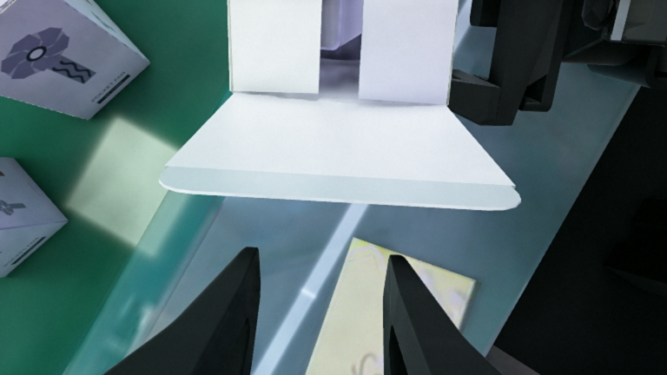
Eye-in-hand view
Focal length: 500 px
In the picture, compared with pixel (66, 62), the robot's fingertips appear lower.
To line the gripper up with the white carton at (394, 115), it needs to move 19 mm to the right.
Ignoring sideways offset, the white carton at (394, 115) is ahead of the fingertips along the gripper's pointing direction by 53 mm.
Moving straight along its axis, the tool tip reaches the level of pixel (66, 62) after 228 mm.
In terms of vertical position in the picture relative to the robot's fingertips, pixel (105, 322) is further down.
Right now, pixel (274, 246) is 303 mm from the gripper tips.
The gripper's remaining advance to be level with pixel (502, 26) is 166 mm.
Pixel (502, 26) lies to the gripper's right.
